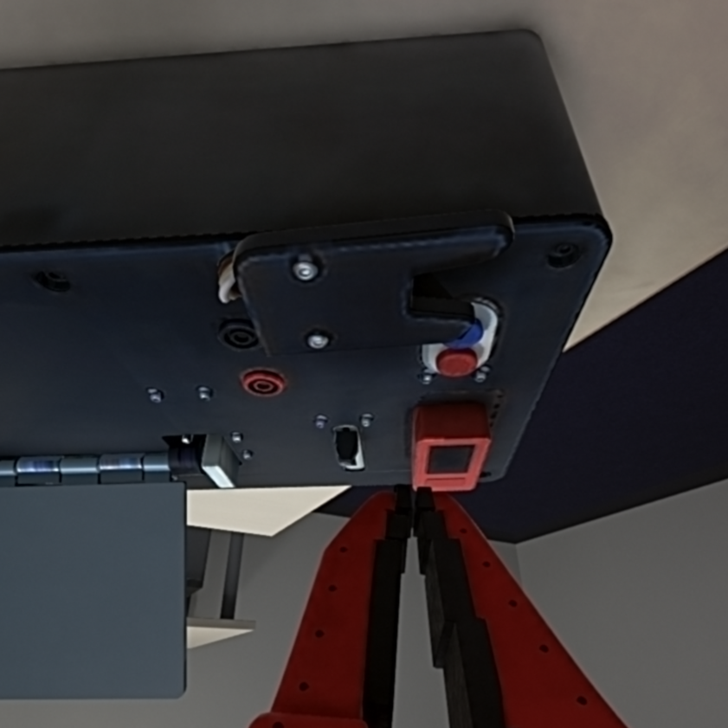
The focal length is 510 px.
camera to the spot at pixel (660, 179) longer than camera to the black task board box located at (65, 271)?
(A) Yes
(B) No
(A)
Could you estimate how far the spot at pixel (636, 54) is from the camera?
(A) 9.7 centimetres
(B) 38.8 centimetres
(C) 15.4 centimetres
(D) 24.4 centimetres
(C)
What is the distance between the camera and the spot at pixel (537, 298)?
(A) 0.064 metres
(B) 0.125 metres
(B)
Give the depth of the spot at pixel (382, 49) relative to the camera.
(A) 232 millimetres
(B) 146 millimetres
(B)
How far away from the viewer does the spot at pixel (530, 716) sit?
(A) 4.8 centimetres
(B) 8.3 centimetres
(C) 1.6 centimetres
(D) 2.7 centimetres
(B)
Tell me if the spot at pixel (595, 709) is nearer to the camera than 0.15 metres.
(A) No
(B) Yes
(B)
